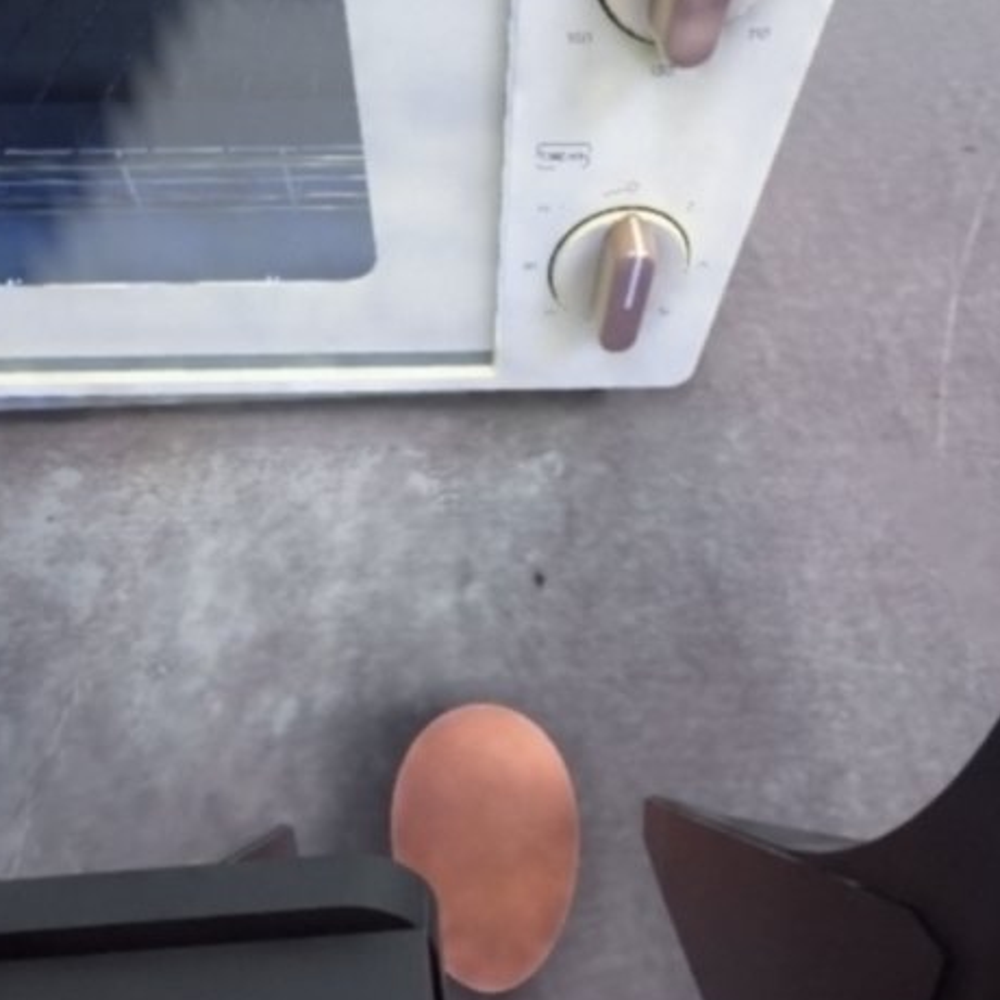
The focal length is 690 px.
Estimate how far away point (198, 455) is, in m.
0.250
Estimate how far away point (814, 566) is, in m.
0.222
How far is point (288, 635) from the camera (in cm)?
21.0
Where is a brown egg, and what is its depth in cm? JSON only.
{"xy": [501, 788], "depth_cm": 14.5}
